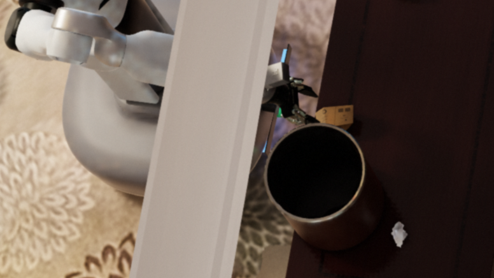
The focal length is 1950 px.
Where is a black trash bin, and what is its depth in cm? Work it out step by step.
Position in the image: (319, 195)
Edge pixels: (286, 218), (364, 154)
Size in pixels = √((364 − 286)² + (218 − 154)²) = 101 px
Actual size ≈ 21.8 cm
Distance = focal length × actual size ÷ size in pixels = 1950 × 21.8 ÷ 101 = 420.9 cm
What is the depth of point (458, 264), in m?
4.317
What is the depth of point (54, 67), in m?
5.674
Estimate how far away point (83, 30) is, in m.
4.063
